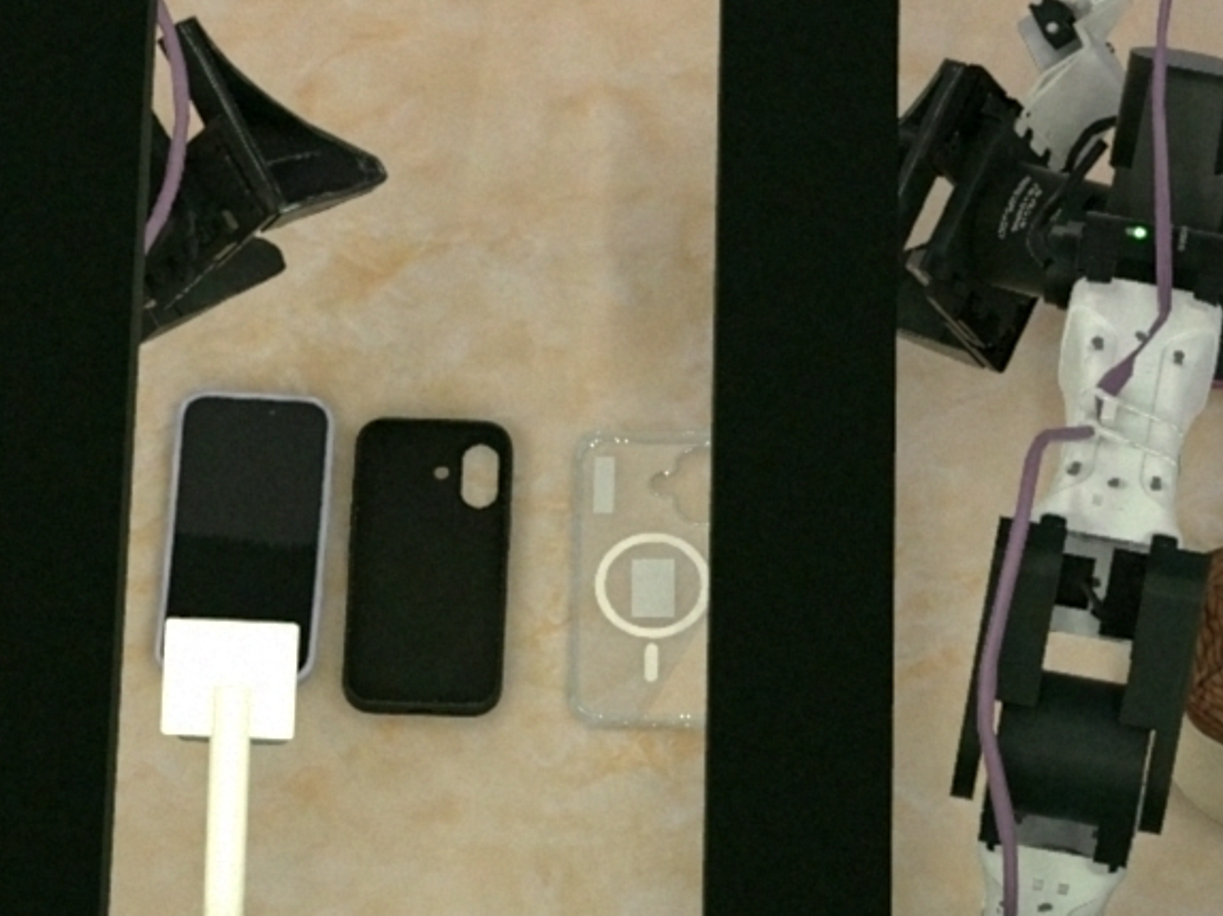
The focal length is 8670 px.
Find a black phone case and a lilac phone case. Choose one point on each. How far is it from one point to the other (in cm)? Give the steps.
Black phone case: pixel (408, 658), depth ≈ 407.7 cm
Lilac phone case: pixel (304, 680), depth ≈ 406.5 cm
Offset across the image ≈ 5.0 cm
Depth offset = 407.7 - 406.5 = 1.2 cm
Straight-line distance = √(offset across the image² + depth offset²) = √(5.0² + 1.2²) = 5.1 cm
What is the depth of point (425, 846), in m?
4.04
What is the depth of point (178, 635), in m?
3.00
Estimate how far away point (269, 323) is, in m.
4.16
